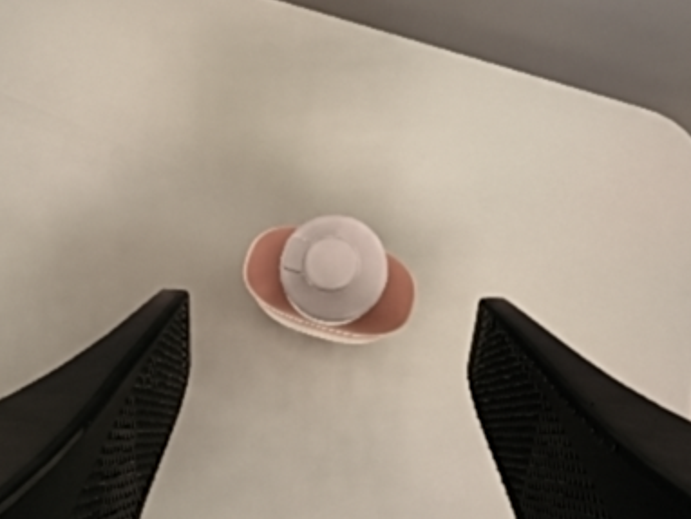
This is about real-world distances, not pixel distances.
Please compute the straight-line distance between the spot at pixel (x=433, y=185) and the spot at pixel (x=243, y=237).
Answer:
It's about 8.9 cm.
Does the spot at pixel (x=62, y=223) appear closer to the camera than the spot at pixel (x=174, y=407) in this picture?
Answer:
No
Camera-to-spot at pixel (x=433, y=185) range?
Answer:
Depth: 24.4 cm.
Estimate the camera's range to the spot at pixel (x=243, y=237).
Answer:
Somewhere near 23.5 cm.
